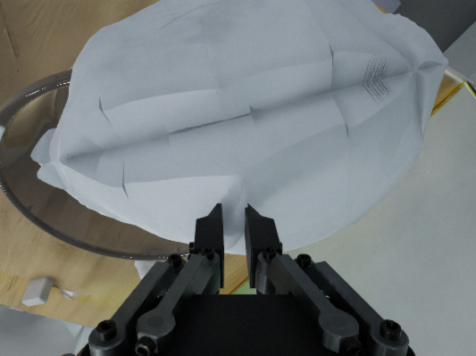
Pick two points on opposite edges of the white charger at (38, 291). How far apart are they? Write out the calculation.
True span ≈ 6.5 cm
Edges: (27, 287), (49, 296)
Apparent span = √((49 - 27)² + (296 - 287)²) = 24 px
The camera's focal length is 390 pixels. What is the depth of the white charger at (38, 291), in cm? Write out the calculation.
Distance from the camera = focal length × true span / apparent span = 390 × 6.5 / 24 = 105.6 cm
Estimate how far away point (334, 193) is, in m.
0.25
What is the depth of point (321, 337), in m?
0.11
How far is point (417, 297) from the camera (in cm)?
55.2
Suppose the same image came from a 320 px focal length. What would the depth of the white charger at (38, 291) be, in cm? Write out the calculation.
Distance from the camera = focal length × true span / apparent span = 320 × 6.5 / 24 = 86.7 cm
